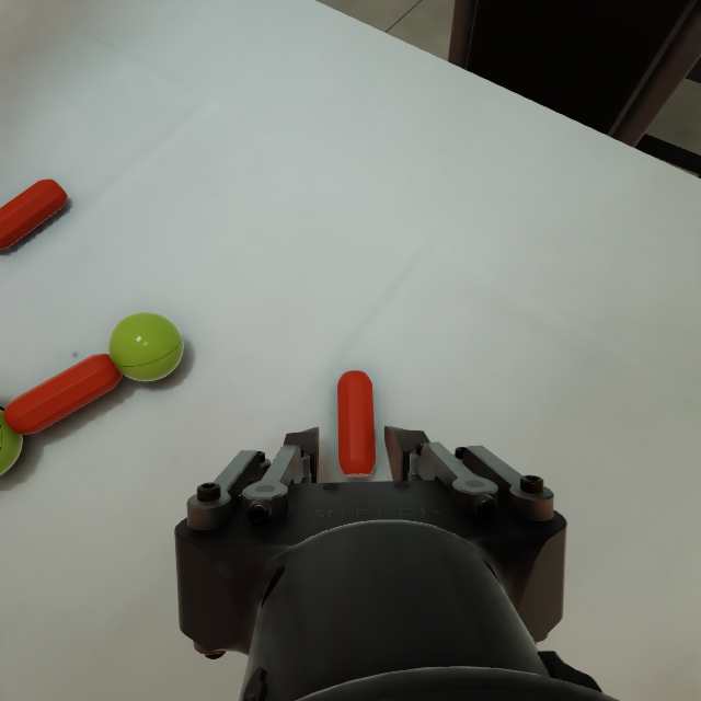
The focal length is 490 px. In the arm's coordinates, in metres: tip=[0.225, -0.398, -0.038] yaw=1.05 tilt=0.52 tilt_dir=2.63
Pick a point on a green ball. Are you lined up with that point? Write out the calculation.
Green ball: pixel (149, 358)
Going straight down, the gripper lands at: (350, 439)
Error right in the picture ≈ -0.094 m
Error up in the picture ≈ 0.034 m
Picture right, in the arm's axes = (cos(yaw), sin(yaw)) = (cos(1.05), sin(1.05)) = (0.498, 0.867)
Picture up, in the arm's axes = (-sin(yaw), cos(yaw)) = (-0.867, 0.498)
Move = error right · picture right + error up · picture up = -0.094 · (0.498, 0.867) + 0.034 · (-0.867, 0.498) = (-0.076, -0.065) m
Target = tip + move = (0.225, -0.398) + (-0.076, -0.065) = (0.149, -0.463) m
Distance to move = √((-0.076)² + (-0.065)²) = 0.100 m
Lined up (within 0.02 m)? 0.100 ≥ 0.02, so no
